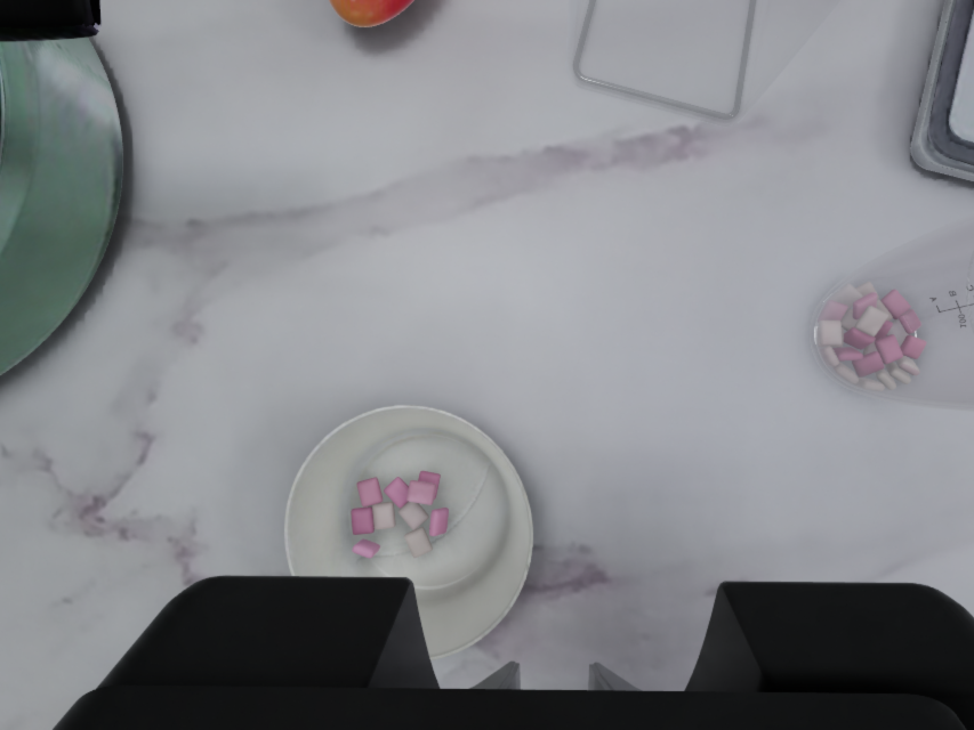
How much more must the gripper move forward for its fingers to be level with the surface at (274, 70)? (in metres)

About 0.265 metres.

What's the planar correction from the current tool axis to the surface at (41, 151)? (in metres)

0.244 metres to the left / 0.124 metres up.

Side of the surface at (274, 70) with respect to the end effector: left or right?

Left.

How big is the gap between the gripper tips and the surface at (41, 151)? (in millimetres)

About 327 millimetres.

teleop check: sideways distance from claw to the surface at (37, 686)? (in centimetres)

28.5 centimetres to the left.

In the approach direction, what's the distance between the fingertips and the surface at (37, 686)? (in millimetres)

About 118 millimetres.

